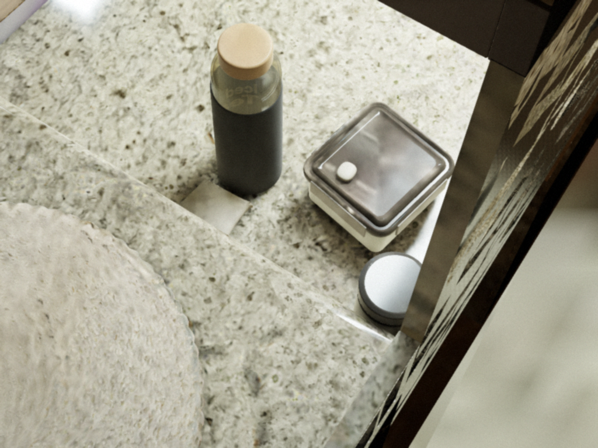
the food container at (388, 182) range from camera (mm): 1122
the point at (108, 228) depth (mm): 1039
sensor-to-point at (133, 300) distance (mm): 1003
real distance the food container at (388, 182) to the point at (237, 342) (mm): 244
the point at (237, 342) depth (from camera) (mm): 993
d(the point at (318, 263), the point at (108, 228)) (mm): 233
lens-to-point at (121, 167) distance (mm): 1199
